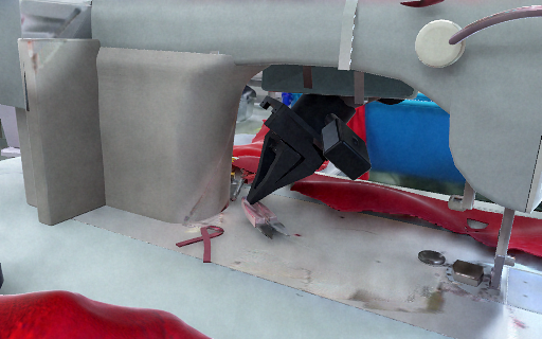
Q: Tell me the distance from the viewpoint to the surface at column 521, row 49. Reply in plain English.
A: Looks like 0.284 metres.
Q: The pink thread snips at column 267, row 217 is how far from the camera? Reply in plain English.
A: The pink thread snips at column 267, row 217 sits about 0.451 metres away.
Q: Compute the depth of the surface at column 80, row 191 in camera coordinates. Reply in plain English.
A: 0.459 metres, roughly.
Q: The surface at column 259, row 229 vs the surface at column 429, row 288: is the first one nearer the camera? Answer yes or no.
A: No.
